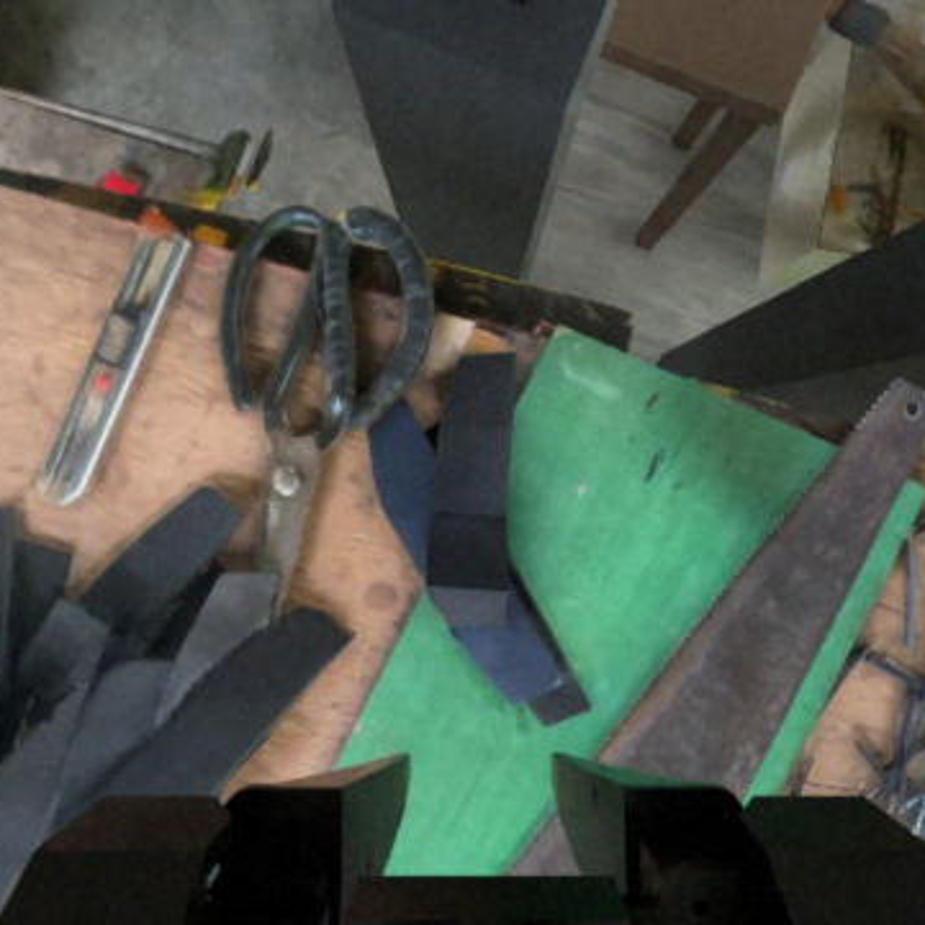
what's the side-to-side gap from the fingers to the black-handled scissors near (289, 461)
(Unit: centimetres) 10 cm to the left.
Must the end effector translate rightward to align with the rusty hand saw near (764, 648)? Yes.
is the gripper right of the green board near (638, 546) No.
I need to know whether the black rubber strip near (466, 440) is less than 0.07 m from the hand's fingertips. No.
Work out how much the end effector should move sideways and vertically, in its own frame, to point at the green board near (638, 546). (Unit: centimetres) 9 cm to the right, then 7 cm up.
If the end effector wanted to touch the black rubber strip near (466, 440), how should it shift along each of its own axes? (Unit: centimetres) 1 cm to the left, then 13 cm up, then 7 cm forward.
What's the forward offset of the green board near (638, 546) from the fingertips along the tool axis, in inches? 3 in.
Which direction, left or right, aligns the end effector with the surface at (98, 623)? Left.
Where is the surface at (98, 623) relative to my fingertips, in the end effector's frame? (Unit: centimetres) 19 cm to the left, then 4 cm up, then 6 cm forward.
